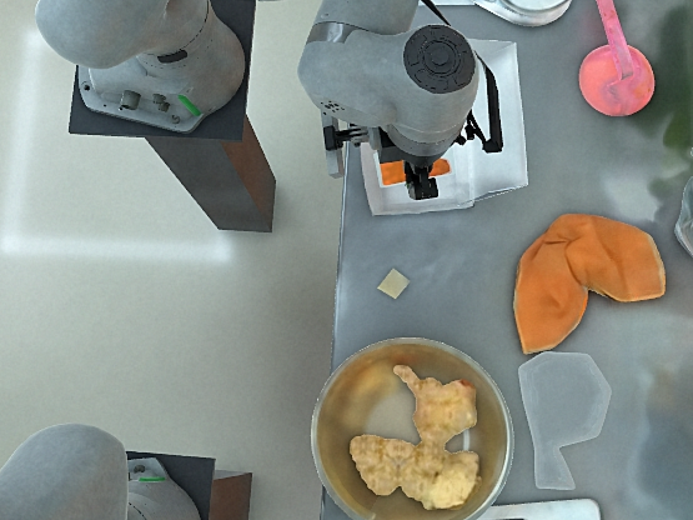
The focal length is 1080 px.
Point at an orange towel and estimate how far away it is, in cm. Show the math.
Pixel: (606, 268)
Edge pixels: (513, 303), (651, 236)
Size in the image = sqrt((651 - 513)^2 + (303 - 236)^2) = 153 px
Actual size ≈ 18.6 cm
Distance = focal length * actual size / size in the image = 1080 * 18.6 / 153 = 131.3 cm
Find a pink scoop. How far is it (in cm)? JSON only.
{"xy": [624, 79], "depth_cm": 135.1}
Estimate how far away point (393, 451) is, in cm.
131.6
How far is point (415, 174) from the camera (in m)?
1.292
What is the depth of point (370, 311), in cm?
137.1
